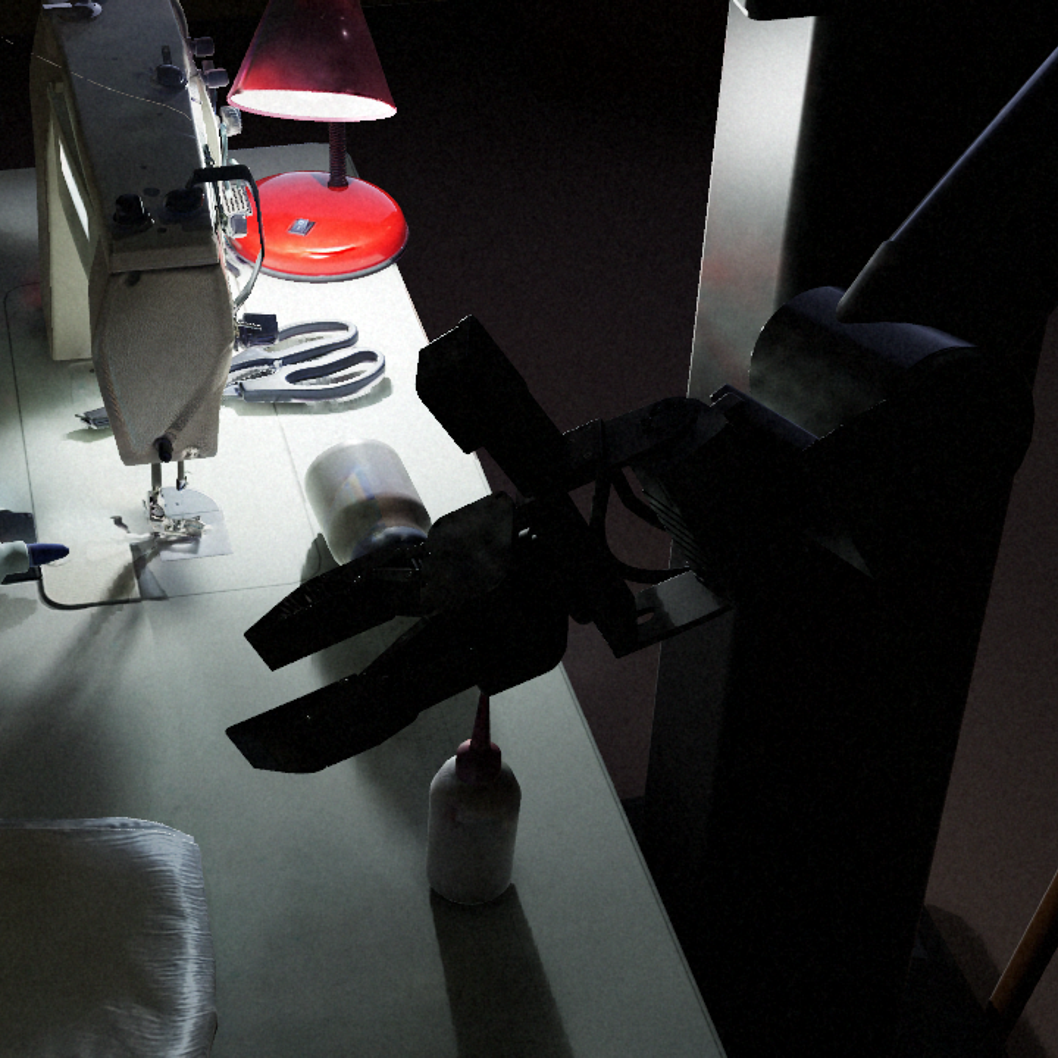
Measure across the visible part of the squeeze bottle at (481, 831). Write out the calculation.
True size ~ 4.6 cm
Edges: (427, 828), (517, 833)
Apparent size = sqrt((517 - 427)**2 + (833 - 828)**2) = 90 px
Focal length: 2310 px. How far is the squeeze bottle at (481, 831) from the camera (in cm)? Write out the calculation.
Distance from the camera = focal length * true size / apparent size = 2310 * 4.6 / 90 = 118.1 cm
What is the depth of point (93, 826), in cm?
121.6
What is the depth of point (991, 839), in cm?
233.4
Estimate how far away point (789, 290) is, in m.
1.38
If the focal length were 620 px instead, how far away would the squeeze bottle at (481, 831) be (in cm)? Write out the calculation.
Distance from the camera = focal length * true size / apparent size = 620 * 4.6 / 90 = 31.7 cm
